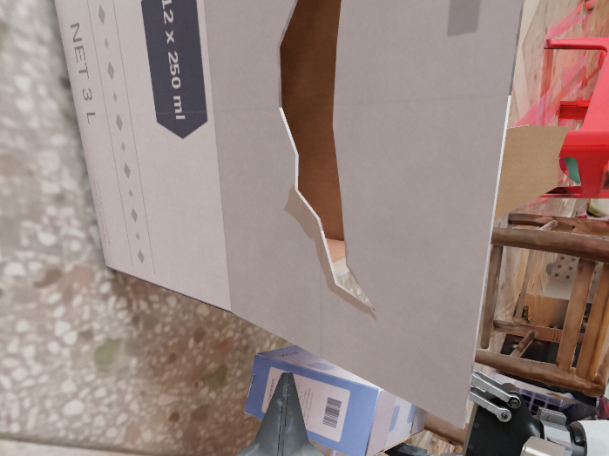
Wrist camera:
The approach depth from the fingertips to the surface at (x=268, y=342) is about 27.9 cm.
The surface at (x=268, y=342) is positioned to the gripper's left.
